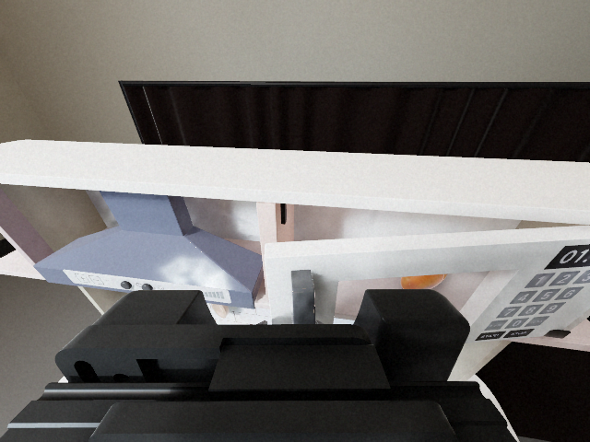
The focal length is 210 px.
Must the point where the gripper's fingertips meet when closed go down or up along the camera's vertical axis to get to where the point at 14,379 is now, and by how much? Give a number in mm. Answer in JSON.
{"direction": "down", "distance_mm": 579}

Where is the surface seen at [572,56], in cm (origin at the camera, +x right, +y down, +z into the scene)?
(138.7, -82.4, 103.0)

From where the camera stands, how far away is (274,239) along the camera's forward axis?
178 millimetres

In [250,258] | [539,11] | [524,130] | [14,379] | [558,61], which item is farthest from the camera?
[558,61]

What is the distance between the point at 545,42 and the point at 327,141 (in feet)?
3.996

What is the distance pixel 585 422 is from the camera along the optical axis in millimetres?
746

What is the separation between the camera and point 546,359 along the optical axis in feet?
3.011

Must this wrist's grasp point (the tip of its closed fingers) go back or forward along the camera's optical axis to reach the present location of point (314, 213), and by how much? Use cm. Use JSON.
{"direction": "forward", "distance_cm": 12.5}

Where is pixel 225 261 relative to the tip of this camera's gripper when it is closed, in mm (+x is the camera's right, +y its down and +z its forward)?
(-76, -31, 82)

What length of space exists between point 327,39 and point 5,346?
2200mm

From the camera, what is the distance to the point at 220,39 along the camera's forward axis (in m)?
1.183

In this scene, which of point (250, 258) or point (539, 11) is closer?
point (250, 258)

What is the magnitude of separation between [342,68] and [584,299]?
138.2cm

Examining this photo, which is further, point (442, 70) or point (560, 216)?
point (442, 70)

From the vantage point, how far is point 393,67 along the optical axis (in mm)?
1147

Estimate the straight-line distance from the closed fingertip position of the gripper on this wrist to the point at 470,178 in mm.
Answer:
195

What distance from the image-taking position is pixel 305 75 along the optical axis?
122.0cm

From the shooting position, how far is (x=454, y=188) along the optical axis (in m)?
0.160

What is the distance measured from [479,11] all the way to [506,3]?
10.7cm

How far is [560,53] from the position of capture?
1030 millimetres

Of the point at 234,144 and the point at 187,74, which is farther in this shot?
the point at 187,74

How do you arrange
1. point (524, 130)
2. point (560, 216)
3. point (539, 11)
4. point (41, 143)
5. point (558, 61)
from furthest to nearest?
point (558, 61) > point (539, 11) > point (524, 130) > point (41, 143) > point (560, 216)

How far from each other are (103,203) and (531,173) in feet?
1.740

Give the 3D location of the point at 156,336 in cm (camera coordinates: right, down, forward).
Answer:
(-2.7, 2.2, 3.9)

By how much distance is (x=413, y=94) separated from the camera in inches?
31.91

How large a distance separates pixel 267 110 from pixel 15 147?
2.604 ft

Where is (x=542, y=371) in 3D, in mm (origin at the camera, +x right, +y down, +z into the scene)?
(1057, 644, 879)
